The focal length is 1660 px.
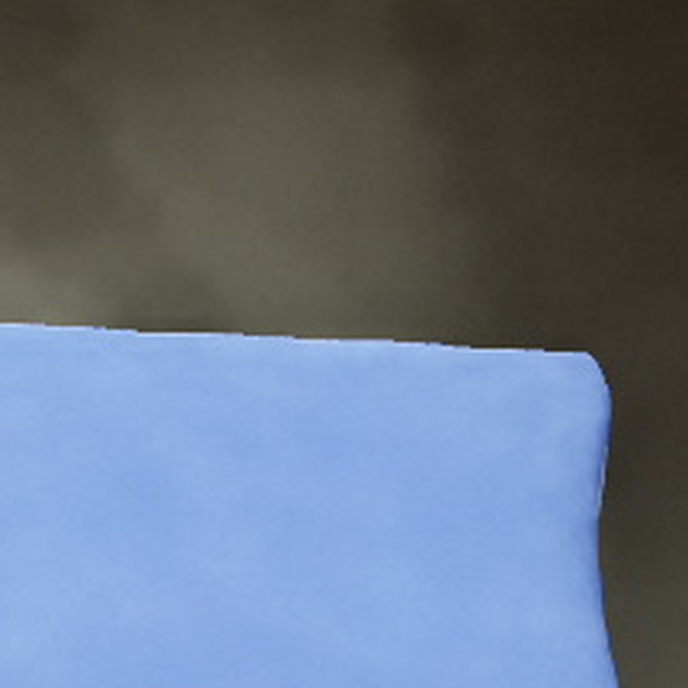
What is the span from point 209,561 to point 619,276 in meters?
0.104

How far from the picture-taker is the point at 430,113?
248 millimetres

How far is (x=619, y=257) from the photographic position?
234mm

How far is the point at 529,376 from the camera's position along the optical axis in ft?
0.518

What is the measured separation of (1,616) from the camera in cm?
14.1

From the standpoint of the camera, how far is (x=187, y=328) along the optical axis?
0.221 m

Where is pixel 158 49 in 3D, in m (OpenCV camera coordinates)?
(-0.028, -0.044, 0.251)

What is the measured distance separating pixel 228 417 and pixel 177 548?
0.047 ft

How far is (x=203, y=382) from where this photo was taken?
0.511ft

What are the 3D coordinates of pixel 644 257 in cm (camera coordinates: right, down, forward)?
(4.2, -1.2, 23.5)

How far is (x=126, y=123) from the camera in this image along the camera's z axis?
0.794 ft

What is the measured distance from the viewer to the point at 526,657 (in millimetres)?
141

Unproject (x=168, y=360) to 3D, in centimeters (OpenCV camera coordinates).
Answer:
(-1.7, 0.2, 15.7)

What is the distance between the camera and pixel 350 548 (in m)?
0.146
